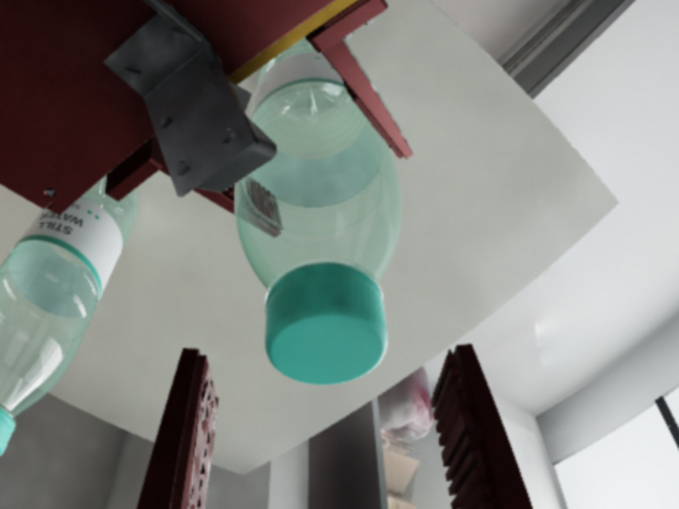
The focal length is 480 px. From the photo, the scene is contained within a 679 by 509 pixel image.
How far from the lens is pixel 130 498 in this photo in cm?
104.6

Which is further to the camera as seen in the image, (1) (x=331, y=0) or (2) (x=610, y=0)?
(2) (x=610, y=0)

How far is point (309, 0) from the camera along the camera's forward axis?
11.7 centimetres

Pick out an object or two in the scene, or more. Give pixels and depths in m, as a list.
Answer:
- clear bottle [54,291]: 0.221 m

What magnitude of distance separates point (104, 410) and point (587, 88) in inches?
50.69

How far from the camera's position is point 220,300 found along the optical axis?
1.355ft

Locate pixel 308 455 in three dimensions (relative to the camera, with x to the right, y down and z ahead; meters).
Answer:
(-0.052, 0.369, 0.818)

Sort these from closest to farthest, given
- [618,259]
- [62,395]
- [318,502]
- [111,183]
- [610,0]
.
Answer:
[111,183] → [62,395] → [318,502] → [610,0] → [618,259]

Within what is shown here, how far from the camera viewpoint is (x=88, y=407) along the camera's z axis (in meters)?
0.531

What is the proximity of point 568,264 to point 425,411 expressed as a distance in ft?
2.242

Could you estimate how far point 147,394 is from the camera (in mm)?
508

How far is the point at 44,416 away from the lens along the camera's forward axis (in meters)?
1.147

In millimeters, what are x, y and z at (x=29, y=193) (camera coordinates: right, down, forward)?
(-112, -19, 145)

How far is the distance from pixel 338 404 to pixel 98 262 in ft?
1.136

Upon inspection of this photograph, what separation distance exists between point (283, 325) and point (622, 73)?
4.408ft

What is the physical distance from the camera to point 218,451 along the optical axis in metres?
0.599

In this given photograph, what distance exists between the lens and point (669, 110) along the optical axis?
1155mm

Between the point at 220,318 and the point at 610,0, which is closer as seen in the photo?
the point at 220,318
